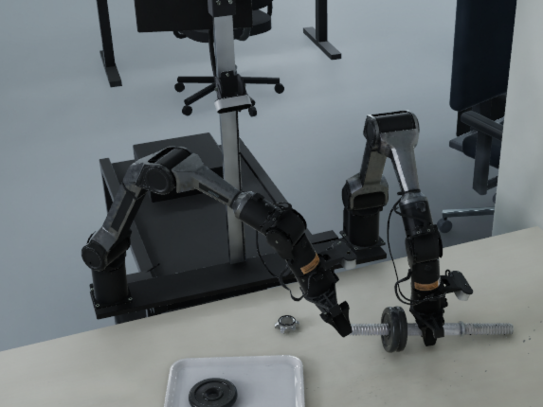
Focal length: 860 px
- What is the true 3D distance from the silver dumbbell bar at (499, 328) to the white tray at (260, 398)?
[A] 0.27 meters
[B] 2.02 meters
[C] 1.03 meters
[D] 0.53 meters
- [D]
- depth from camera for pixel (379, 327)
[A] 3.21 meters
[B] 5.95 meters
[C] 1.73 meters
- [C]
- Please report the distance between the lens and the silver dumbbell bar at (499, 328).
[A] 1.77 meters
[B] 0.95 meters
[C] 3.32 meters
- [A]
